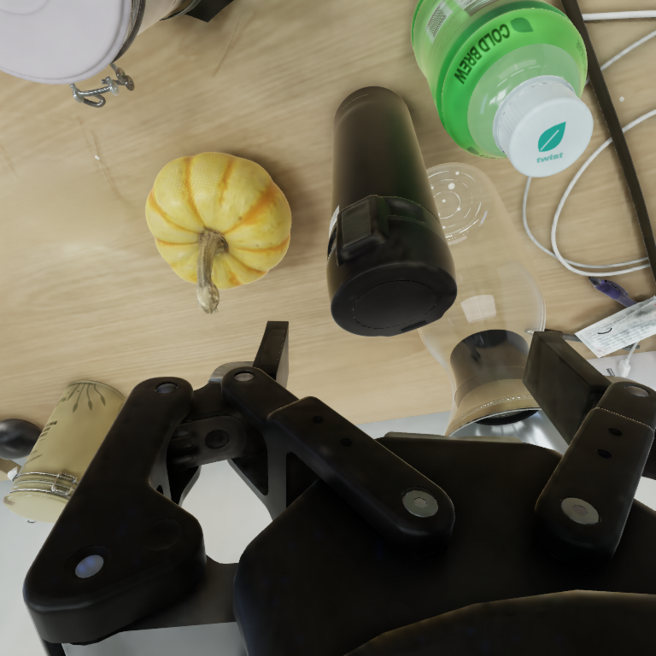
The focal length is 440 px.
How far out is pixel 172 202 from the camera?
0.345 meters

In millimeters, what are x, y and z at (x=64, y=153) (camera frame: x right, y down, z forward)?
(-234, -155, 387)

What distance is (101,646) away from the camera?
62mm

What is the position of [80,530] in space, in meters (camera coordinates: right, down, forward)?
(-0.039, 0.031, 0.068)

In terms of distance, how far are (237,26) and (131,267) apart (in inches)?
10.53

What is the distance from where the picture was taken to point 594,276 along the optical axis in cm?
46.6

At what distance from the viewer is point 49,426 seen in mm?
575

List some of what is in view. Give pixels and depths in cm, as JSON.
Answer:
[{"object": "black cable", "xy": [592, 66], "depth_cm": 31.6}, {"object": "yellow pumpkin", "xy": [241, 222], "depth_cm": 35.5}]

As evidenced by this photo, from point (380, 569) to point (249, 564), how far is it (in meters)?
0.020

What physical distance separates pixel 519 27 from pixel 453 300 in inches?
4.56

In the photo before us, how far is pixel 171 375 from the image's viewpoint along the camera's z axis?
609 mm

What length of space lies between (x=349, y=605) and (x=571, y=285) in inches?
19.62

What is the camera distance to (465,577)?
0.065 metres

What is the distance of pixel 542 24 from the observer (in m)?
0.177

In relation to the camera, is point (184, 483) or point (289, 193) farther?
point (289, 193)

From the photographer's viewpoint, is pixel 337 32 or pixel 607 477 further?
pixel 337 32

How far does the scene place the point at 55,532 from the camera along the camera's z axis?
0.067m
